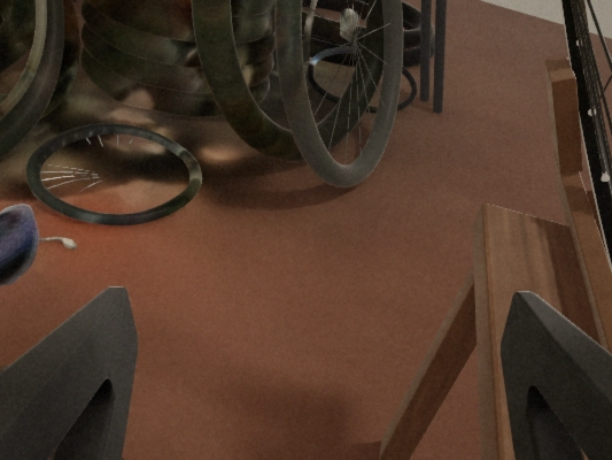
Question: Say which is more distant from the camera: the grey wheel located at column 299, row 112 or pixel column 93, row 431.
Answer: The farther one is the grey wheel located at column 299, row 112.

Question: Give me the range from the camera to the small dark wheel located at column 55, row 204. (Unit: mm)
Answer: That's 1072 millimetres.

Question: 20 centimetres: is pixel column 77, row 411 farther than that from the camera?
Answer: No.

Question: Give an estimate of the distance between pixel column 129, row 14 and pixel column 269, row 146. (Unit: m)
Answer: 0.390 metres

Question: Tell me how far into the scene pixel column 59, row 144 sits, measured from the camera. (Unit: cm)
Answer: That's 122.7 centimetres.

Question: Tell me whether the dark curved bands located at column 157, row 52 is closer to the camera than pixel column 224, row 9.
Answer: No.

